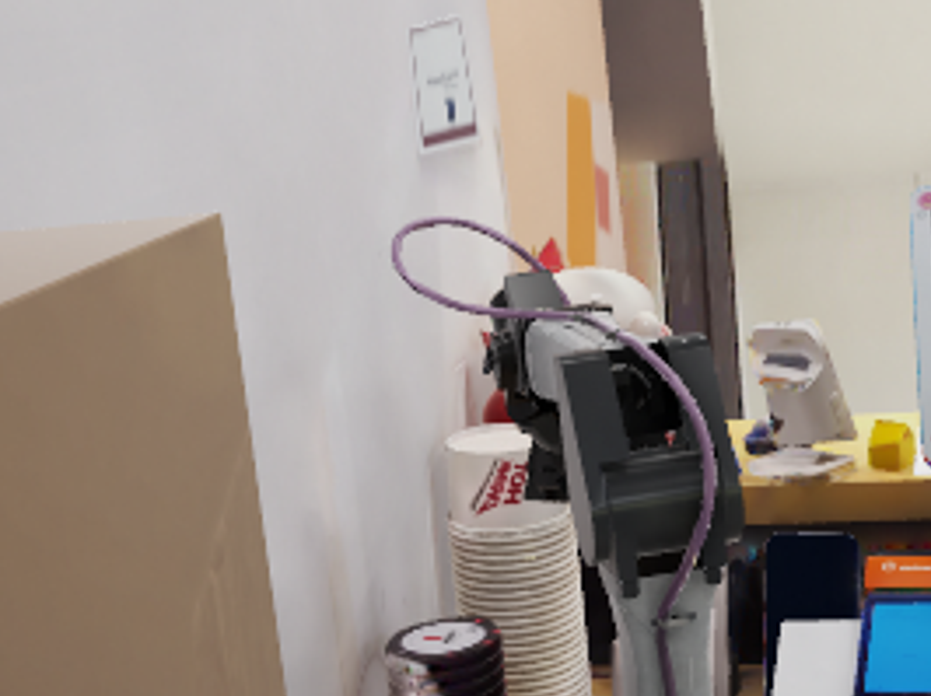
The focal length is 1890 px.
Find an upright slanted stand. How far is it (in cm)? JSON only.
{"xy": [820, 410], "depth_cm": 183.4}
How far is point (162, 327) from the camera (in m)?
0.862
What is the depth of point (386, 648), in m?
1.587
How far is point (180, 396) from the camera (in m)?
0.876
